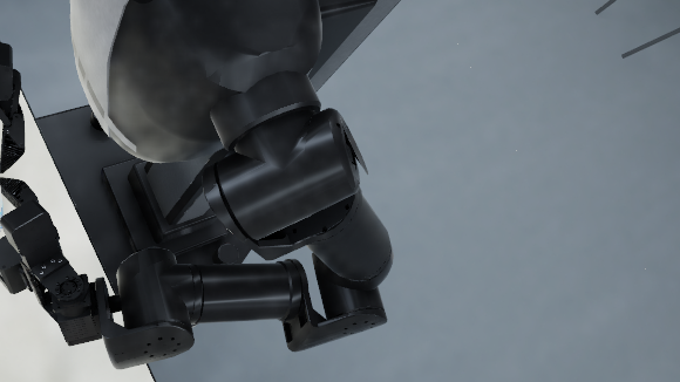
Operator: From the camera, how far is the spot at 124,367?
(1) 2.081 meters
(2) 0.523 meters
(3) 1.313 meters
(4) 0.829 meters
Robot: 4
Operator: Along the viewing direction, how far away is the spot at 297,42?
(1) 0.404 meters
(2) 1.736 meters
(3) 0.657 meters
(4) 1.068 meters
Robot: 3
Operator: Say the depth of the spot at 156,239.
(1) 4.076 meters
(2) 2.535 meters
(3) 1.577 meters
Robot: 3
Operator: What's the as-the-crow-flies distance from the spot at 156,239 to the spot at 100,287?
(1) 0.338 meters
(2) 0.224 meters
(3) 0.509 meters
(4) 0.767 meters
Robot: 4
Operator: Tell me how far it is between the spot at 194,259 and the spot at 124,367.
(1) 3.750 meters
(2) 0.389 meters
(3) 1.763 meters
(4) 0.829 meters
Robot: 4
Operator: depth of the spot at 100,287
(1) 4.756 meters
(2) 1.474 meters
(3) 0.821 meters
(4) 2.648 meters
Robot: 3
